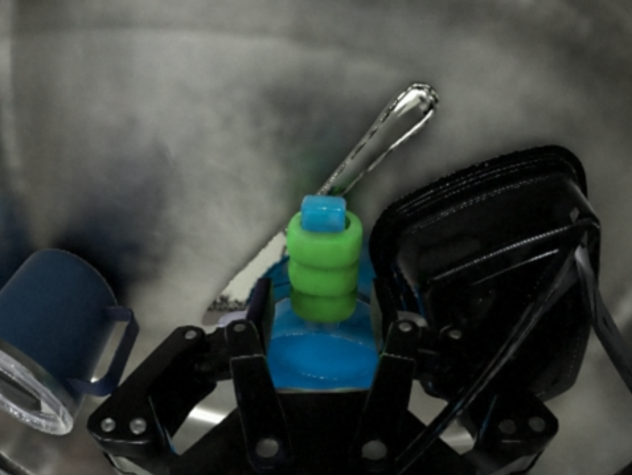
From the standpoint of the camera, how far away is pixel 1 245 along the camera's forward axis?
0.186m

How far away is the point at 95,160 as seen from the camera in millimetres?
179

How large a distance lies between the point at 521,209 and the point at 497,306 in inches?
2.07

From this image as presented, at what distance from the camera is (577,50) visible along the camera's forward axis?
0.137 metres

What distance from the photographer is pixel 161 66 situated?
15.2 cm

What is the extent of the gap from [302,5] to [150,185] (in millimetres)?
130

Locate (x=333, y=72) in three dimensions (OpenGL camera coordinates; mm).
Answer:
(8, 80, -156)

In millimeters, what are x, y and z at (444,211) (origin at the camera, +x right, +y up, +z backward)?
(69, 14, -178)

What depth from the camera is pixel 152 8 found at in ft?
0.442

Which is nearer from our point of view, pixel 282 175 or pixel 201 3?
pixel 201 3

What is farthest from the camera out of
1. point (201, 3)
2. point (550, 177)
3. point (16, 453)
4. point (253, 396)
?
point (16, 453)

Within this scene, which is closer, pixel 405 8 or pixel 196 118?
pixel 405 8

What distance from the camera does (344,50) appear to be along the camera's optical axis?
0.150m

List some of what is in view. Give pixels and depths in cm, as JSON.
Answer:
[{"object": "dark blue thermo cup", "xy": [70, 312], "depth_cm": 17.6}, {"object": "knife", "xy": [413, 113], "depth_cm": 15.6}, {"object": "travel mug lid", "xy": [50, 414], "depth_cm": 16.7}]

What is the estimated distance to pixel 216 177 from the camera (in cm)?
18.7

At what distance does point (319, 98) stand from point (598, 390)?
0.348m

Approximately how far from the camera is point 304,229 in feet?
0.515

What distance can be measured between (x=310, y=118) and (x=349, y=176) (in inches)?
1.42
